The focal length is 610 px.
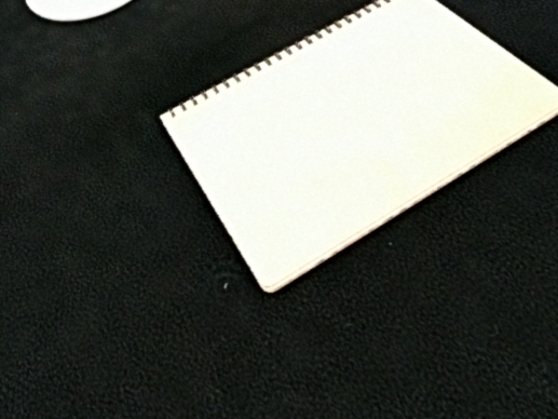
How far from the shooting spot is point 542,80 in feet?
1.221

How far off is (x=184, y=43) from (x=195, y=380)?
261 mm

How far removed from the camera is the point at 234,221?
0.353m

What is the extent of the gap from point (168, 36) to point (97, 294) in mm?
219

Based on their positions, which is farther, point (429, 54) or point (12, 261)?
point (429, 54)

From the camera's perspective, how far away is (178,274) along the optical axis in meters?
0.350

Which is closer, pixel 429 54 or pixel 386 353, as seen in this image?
pixel 386 353

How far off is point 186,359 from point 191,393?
1.8 centimetres

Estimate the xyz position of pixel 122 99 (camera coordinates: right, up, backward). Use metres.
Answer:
(-0.114, 0.081, -0.437)

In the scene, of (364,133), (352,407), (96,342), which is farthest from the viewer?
(364,133)

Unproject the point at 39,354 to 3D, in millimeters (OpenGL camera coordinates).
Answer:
(-130, -78, -338)

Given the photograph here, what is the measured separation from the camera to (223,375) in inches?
12.38

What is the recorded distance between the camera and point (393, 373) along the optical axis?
30.1 centimetres

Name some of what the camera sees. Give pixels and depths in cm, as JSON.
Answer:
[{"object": "cream notebook", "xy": [372, 75], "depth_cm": 39.8}]

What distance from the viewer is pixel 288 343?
12.51 inches

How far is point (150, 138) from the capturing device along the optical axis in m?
0.412

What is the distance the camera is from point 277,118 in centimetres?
39.1

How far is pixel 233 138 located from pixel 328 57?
0.299ft
